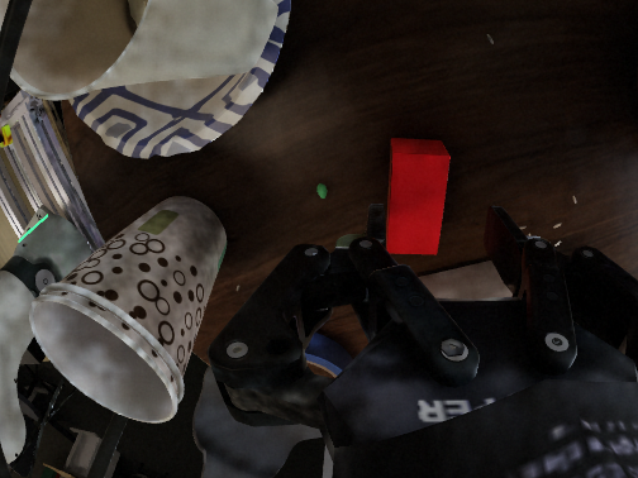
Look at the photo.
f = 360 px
Which is at a greater distance from the camera, the red block at x=422, y=186 or the spot at x=503, y=390?
A: the spot at x=503, y=390
B: the red block at x=422, y=186
B
Tell me how far into the scene the patterned white cup at x=146, y=290 sits, measured from the camera.
A: 46.6 inches
B: 11.7 inches
C: 5.8 inches
D: 23.3 inches
C
Tell me the distance from the camera to the patterned paper cup at x=98, y=344.
A: 7.2 inches
B: 4.0 inches
A
How far away from the viewer does the spot at x=629, y=194 sit?
A: 11.4 inches
B: 7.0 inches
B
How far off is the spot at x=266, y=420 from whoever took this picture?
A: 3.4 inches
B: 1.9 inches
A
Please compute the straight-line distance between the patterned white cup at x=146, y=290 and the patterned paper cup at x=98, y=344.
A: 1.9 inches
B: 1.1 inches
C: 3.0 inches
D: 4.9 inches
C
What's the depth to the spot at x=414, y=18?
A: 6.0 inches
B: 12.1 inches
A
